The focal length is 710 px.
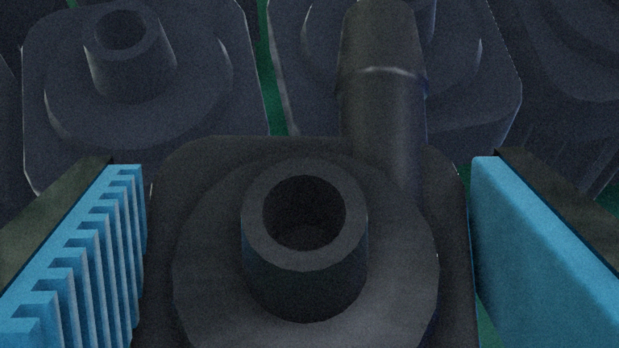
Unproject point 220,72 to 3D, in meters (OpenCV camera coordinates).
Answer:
(-0.015, -0.017, 0.118)

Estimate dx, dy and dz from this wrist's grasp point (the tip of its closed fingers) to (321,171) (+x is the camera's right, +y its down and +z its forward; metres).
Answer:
(0.002, -0.006, -0.018)

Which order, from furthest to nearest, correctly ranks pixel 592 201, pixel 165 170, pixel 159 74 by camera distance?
pixel 159 74 > pixel 165 170 > pixel 592 201

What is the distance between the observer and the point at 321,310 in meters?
0.07

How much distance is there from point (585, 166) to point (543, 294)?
0.09 metres

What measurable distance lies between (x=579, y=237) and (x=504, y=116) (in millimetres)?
60

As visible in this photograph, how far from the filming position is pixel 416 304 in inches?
3.05

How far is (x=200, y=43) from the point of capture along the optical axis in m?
0.12

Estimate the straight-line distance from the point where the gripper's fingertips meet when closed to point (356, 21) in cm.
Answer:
3.1

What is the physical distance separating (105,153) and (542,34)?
7.8 centimetres

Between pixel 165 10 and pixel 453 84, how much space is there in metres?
0.05

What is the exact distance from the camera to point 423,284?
0.08 m

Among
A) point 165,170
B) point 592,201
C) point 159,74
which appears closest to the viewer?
point 592,201

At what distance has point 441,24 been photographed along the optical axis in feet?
0.40

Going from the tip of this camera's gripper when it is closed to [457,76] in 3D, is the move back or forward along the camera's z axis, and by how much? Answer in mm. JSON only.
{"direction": "forward", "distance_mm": 30}

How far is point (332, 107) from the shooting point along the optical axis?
0.390ft

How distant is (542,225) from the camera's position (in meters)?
0.06

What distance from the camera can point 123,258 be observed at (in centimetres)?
7.4

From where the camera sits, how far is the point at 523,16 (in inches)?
5.05

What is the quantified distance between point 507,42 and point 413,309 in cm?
7.5

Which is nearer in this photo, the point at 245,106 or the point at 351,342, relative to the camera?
the point at 351,342

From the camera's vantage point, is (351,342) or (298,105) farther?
(298,105)

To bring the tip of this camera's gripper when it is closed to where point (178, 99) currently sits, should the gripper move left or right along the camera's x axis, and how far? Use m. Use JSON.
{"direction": "left", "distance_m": 0.021}

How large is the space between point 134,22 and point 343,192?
0.06 m

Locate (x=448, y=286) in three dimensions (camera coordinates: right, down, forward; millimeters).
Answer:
(16, 13, 83)

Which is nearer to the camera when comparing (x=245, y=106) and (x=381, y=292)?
(x=381, y=292)

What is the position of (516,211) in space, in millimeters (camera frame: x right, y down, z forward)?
(20, 4, 69)
